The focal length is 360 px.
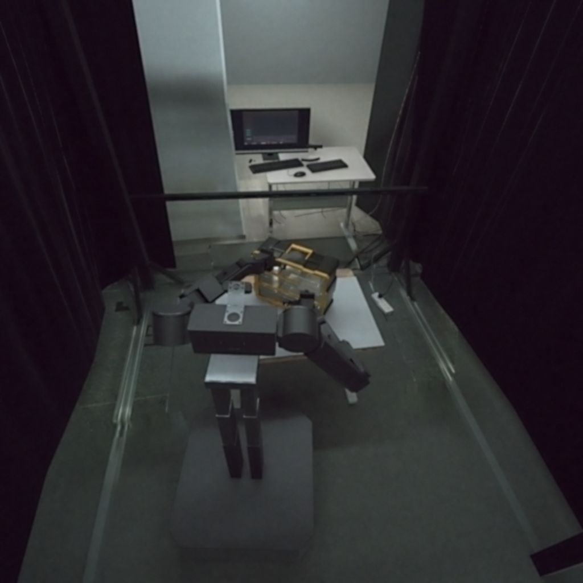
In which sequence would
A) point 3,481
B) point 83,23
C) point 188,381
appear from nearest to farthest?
point 3,481 → point 83,23 → point 188,381

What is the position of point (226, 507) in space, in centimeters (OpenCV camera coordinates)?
(-27.9, 92.4, 154.7)

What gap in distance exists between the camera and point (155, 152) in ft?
7.328

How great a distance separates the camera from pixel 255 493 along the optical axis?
1.590m

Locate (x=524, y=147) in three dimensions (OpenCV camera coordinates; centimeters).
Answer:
(112.6, -69.9, 175.1)

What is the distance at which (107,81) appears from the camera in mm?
1930

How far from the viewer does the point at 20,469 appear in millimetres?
1557

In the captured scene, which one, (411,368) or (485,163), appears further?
(411,368)

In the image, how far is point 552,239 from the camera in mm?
1656

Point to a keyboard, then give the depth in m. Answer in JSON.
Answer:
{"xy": [341, 164], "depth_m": 2.856}

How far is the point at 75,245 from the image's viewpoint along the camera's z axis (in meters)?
2.044

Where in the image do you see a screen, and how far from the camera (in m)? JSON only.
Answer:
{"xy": [253, 124], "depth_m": 2.763}

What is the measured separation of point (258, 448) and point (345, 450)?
0.766 metres

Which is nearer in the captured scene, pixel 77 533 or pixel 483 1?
pixel 77 533

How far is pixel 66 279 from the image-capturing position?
6.274 feet

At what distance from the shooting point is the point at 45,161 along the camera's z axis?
5.507 feet

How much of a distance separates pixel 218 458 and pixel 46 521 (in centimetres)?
87.0

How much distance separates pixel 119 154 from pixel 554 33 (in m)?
2.296

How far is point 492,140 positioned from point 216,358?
1869mm
